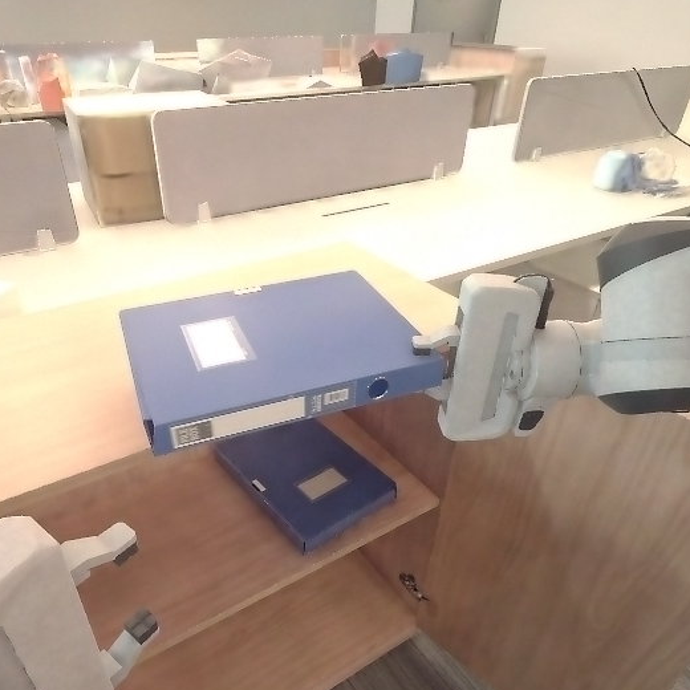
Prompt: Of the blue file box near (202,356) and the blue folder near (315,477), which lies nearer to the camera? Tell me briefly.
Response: Going with the blue file box.

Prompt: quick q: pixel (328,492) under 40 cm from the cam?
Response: Nope

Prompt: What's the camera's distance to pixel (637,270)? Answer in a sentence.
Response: It's roughly 52.1 cm from the lens.

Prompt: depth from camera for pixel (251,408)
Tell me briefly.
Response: Roughly 51.9 cm.

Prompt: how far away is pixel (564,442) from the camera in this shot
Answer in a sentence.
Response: That's 85.3 cm.

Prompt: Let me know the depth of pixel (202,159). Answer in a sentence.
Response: That's 160.4 cm.

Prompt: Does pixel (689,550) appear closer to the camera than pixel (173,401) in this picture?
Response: Nope

